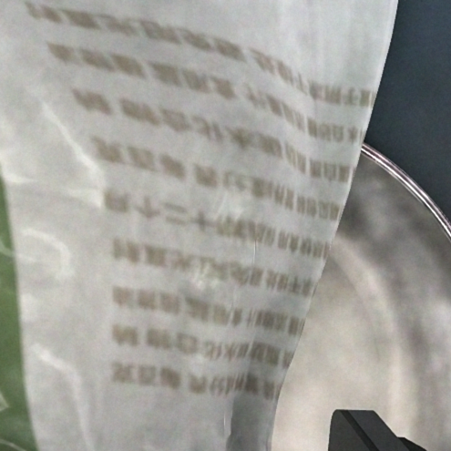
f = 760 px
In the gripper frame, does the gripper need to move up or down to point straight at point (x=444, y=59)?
In gripper coordinates, pointing straight at point (x=444, y=59) requires the gripper to move up.
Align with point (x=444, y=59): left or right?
Going by the photo, right.
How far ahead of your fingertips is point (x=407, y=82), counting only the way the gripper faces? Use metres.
Point (x=407, y=82) is 0.027 m ahead.
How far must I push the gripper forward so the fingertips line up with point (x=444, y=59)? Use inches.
Roughly 1.1 in ahead of the tips.
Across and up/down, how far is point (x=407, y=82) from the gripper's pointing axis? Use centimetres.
It's 6.5 cm to the right and 7.0 cm up.
